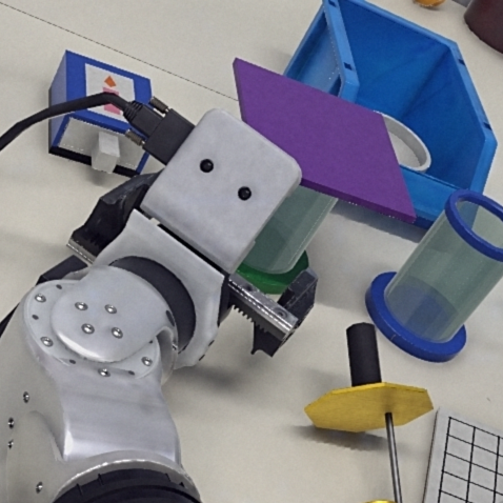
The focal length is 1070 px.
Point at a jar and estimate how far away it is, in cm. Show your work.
Pixel: (449, 249)
Endpoints: (394, 345), (499, 205)
Size in pixels = √((499 - 394)² + (345 - 205)²) = 175 px
True size ≈ 10.5 cm
Depth = focal length · true size / size in pixels = 1070 · 10.5 / 175 = 64.2 cm
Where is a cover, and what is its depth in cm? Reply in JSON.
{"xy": [334, 141], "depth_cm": 58.5}
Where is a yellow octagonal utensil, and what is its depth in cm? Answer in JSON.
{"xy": [366, 410], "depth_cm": 53.8}
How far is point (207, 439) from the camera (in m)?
0.511
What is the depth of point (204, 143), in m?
0.448
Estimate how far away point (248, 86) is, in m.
0.581
